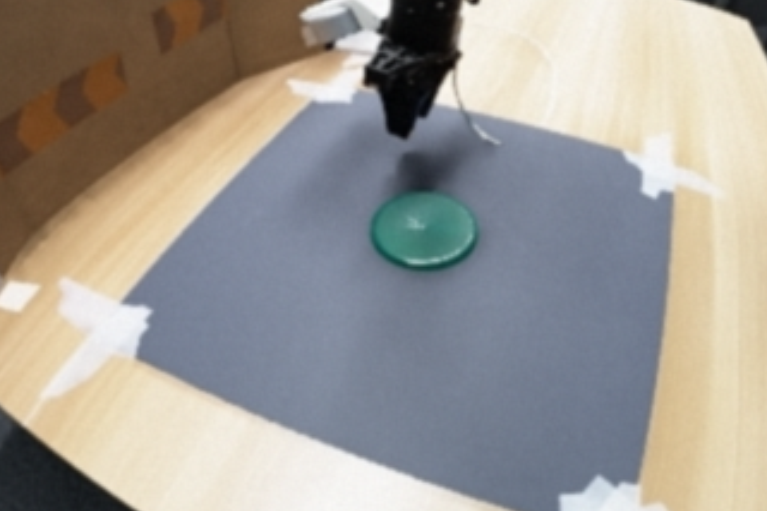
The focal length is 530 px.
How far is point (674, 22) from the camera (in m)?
0.787
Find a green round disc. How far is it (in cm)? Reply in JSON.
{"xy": [413, 241], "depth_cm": 41.9}
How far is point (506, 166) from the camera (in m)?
0.490
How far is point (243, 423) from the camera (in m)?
0.326
